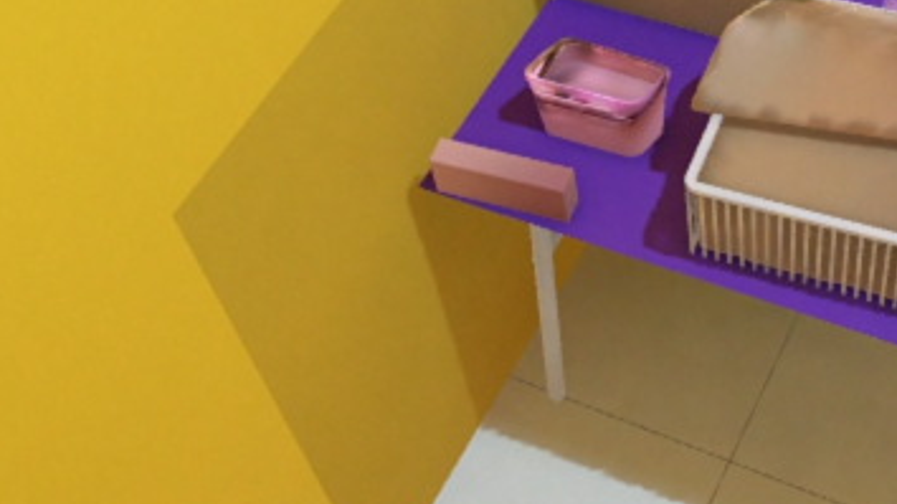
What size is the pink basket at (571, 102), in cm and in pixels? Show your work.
Actual span ≈ 16.6 cm
Edges: (524, 75), (663, 115)
Span in pixels = √((663 - 524)² + (115 - 75)²) = 145 px
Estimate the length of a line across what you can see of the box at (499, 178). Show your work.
Actual span ≈ 17.5 cm
Edges: (428, 161), (577, 197)
Span in pixels = √((577 - 428)² + (197 - 161)²) = 153 px
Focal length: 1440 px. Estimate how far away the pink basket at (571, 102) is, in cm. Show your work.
Depth = focal length · actual span / span in pixels = 1440 · 16.6 / 145 = 164.9 cm
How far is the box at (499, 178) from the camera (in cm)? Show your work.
Depth = focal length · actual span / span in pixels = 1440 · 17.5 / 153 = 164.7 cm
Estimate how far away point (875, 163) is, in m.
1.507
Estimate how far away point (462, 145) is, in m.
1.643
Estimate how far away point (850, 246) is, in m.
1.491
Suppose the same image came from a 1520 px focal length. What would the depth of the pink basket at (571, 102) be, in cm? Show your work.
Depth = focal length · actual span / span in pixels = 1520 · 16.6 / 145 = 174.0 cm
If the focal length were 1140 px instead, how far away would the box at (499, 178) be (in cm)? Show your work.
Depth = focal length · actual span / span in pixels = 1140 · 17.5 / 153 = 130.4 cm
